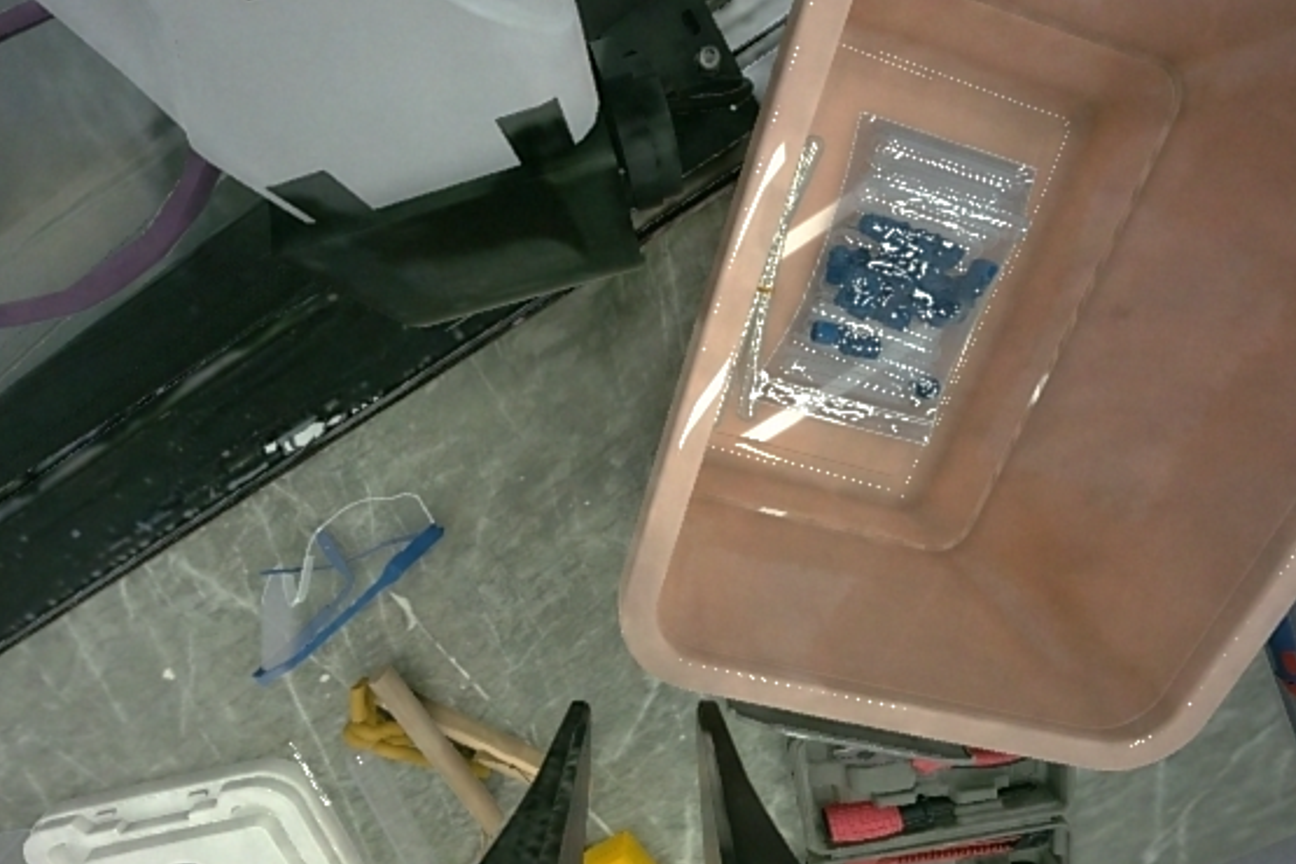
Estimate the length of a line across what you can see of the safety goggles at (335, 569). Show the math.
Physical size ≈ 13.0 cm
Edge pixels: (261, 634), (419, 497)
Size in pixels = √((419 - 261)² + (634 - 497)²) = 209 px
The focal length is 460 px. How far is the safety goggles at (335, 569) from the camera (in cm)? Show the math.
Depth = focal length × physical size / size in pixels = 460 × 13.0 / 209 = 28.6 cm
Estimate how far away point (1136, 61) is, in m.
0.20
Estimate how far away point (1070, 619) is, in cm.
20.1
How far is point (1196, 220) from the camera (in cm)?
19.1
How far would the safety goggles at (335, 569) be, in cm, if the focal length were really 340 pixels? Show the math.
Depth = focal length × physical size / size in pixels = 340 × 13.0 / 209 = 21.1 cm
